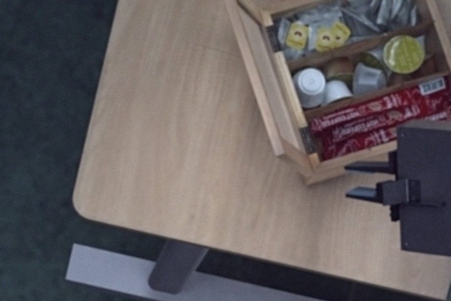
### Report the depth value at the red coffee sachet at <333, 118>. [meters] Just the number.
2.47

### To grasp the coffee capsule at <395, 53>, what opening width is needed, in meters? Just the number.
0.05

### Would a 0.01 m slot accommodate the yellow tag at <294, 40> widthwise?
no

